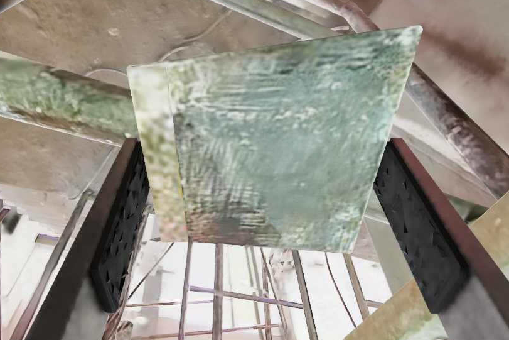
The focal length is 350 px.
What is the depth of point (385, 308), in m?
0.340
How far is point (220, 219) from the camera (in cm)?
14.7
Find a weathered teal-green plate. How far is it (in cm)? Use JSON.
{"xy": [203, 138], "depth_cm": 12.2}
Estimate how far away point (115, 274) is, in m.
0.096
